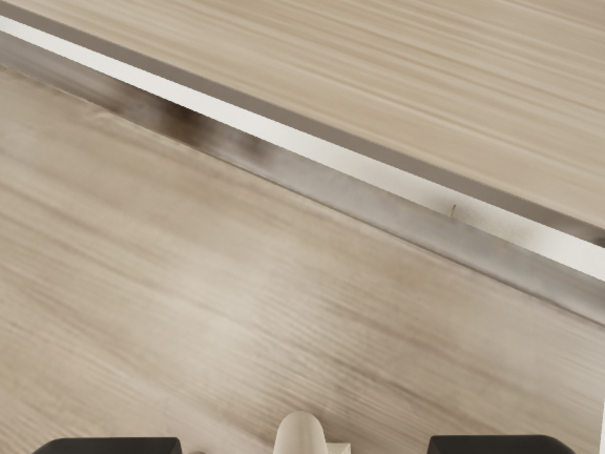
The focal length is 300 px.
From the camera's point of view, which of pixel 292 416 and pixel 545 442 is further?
pixel 292 416

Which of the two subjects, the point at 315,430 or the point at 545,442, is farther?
the point at 315,430

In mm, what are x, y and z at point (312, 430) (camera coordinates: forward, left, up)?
(154, -5, -114)

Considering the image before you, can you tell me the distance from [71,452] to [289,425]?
15.2cm

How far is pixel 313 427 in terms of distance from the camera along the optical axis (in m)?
0.16

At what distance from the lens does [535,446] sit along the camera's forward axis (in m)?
0.04

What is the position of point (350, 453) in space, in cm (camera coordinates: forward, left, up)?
(19.6, -3.3, -16.1)

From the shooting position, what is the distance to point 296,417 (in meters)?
0.17

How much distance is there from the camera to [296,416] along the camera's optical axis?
17.3 centimetres

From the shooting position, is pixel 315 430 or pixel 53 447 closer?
pixel 53 447

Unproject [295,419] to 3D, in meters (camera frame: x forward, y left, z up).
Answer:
(0.168, 0.004, -0.118)

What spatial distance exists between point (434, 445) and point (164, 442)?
0.124 ft

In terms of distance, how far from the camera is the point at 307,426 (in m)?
0.16

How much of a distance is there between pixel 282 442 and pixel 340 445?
0.08m

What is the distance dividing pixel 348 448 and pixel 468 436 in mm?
197

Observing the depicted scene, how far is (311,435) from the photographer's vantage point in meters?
0.15

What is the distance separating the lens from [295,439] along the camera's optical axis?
138mm

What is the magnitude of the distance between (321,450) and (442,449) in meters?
0.12

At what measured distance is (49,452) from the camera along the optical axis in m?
0.04

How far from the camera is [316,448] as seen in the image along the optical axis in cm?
13.3

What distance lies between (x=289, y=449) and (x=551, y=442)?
0.400ft
